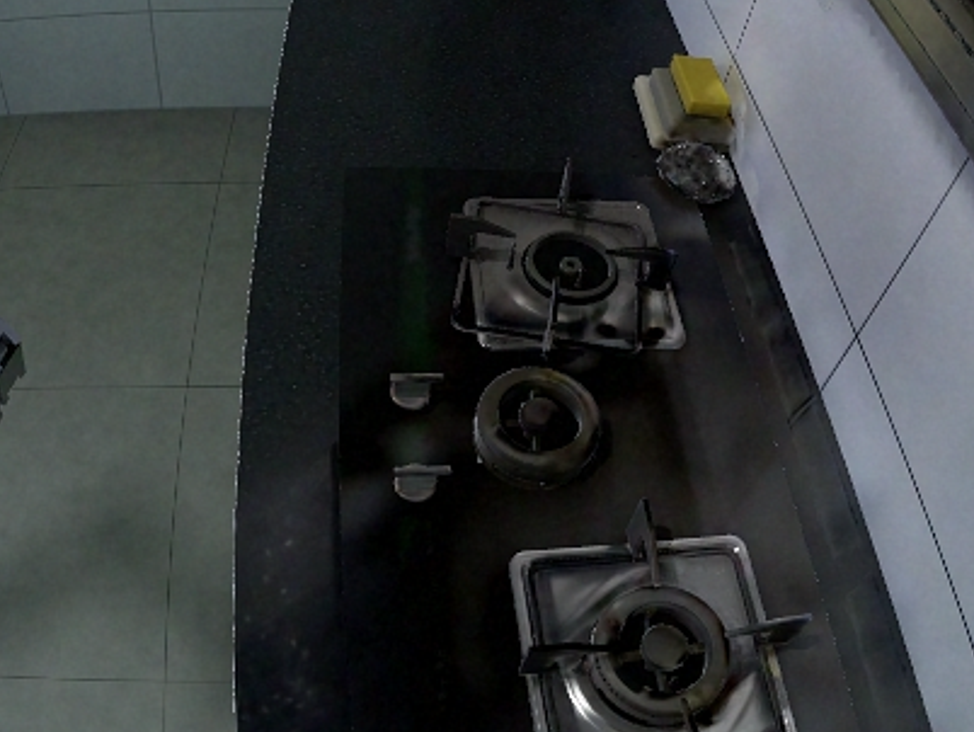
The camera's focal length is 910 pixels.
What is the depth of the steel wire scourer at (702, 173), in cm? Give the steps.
Real span ≈ 8.6 cm
Endpoints: (659, 173), (733, 173)
Span in pixels = 733 - 659 = 74 px
Distance = focal length × real span / span in pixels = 910 × 8.6 / 74 = 105.8 cm
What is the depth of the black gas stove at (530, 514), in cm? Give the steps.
Real span ≈ 39.4 cm
Endpoints: (341, 534), (789, 489)
Span in pixels = √((789 - 341)² + (534 - 489)²) = 450 px
Distance = focal length × real span / span in pixels = 910 × 39.4 / 450 = 79.7 cm
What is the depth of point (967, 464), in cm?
67.9
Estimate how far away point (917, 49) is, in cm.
62.0
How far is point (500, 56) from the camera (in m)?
1.135
